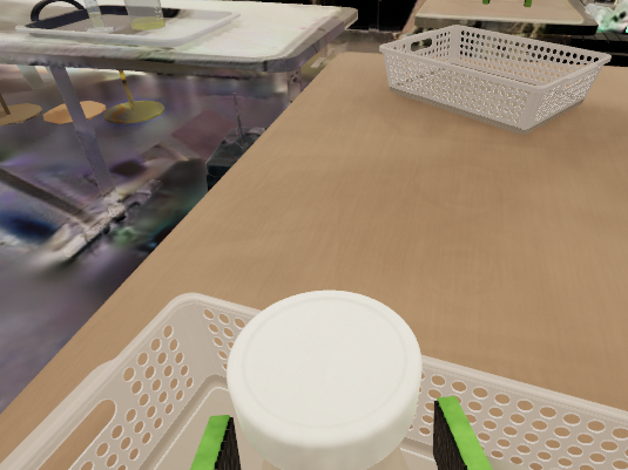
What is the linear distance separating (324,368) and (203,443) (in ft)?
0.15

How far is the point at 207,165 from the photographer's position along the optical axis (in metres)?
1.18

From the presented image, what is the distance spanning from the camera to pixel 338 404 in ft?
0.35

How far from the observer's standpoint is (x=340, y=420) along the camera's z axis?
4.10 inches

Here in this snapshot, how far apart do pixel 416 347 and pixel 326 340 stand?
1.01 inches

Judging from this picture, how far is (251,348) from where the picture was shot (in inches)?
4.93

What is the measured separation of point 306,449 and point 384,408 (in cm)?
2.1

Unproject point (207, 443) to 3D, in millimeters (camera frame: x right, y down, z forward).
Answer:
(-31, 62, 127)

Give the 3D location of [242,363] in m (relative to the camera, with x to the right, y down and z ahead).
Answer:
(-0.019, 0.036, 0.120)

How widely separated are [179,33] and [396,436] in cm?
128.2

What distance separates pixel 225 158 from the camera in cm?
119.9

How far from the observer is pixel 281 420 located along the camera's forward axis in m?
0.10

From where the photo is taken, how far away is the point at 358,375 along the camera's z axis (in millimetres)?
114

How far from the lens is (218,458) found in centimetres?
12.1
